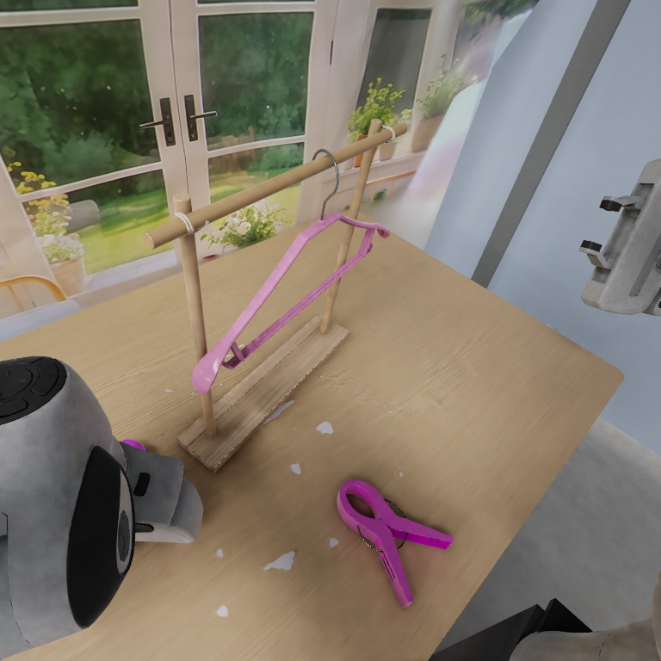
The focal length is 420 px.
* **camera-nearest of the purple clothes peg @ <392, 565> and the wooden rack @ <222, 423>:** purple clothes peg
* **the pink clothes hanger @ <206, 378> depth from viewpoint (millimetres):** 431
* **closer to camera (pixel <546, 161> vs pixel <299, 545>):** pixel <299, 545>
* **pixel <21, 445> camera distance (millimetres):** 252
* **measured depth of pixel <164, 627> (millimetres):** 435
